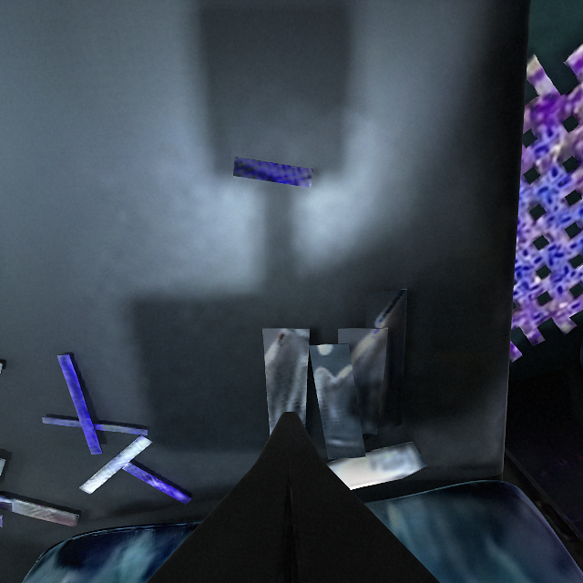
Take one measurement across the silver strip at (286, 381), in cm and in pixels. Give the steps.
True size ~ 1.5 cm
Edges: (265, 381), (306, 381)
Apparent size = 306 - 265 = 41 px
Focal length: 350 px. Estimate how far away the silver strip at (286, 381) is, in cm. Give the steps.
Distance = focal length * true size / apparent size = 350 * 1.5 / 41 = 12.8 cm
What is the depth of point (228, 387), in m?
0.13
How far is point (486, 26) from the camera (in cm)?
9.3
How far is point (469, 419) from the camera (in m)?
0.14
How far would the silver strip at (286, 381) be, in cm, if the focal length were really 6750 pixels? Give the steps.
Distance = focal length * true size / apparent size = 6750 * 1.5 / 41 = 247.0 cm
